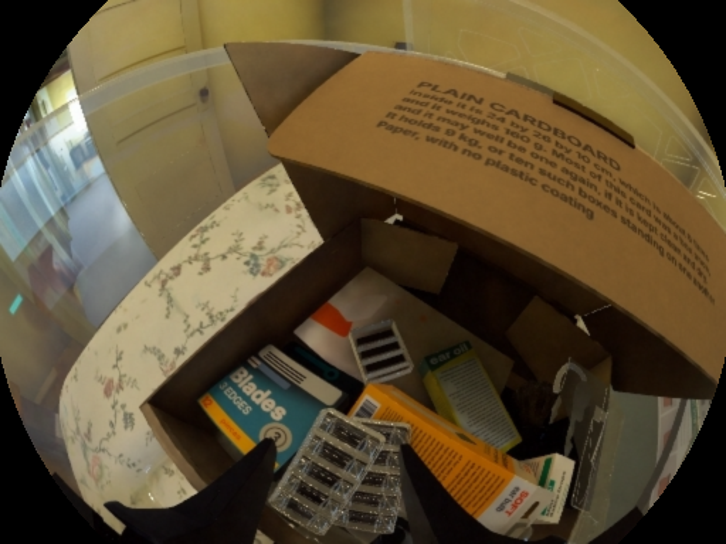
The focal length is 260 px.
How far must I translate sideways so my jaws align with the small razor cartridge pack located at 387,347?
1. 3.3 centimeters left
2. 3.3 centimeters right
2. 3.3 centimeters right
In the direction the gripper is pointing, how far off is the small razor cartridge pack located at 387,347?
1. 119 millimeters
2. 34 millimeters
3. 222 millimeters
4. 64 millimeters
1. 119 millimeters
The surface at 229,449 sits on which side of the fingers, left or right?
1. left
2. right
1. left
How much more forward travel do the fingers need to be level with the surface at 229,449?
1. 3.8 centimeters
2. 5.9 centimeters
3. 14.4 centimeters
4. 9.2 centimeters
2. 5.9 centimeters
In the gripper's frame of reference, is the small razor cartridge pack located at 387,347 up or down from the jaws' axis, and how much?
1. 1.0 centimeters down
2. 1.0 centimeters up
1. 1.0 centimeters down
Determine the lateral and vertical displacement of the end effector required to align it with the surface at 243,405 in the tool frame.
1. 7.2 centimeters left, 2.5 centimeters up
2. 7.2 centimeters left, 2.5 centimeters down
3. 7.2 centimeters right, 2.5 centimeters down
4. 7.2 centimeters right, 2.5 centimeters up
2. 7.2 centimeters left, 2.5 centimeters down
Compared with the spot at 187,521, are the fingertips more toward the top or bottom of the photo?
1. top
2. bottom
1. top
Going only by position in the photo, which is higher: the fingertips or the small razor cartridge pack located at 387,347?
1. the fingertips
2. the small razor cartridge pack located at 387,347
2. the small razor cartridge pack located at 387,347
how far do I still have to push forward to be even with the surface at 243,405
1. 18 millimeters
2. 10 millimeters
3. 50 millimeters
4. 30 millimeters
3. 50 millimeters
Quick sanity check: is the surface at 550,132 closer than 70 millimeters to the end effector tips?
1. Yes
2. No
2. No
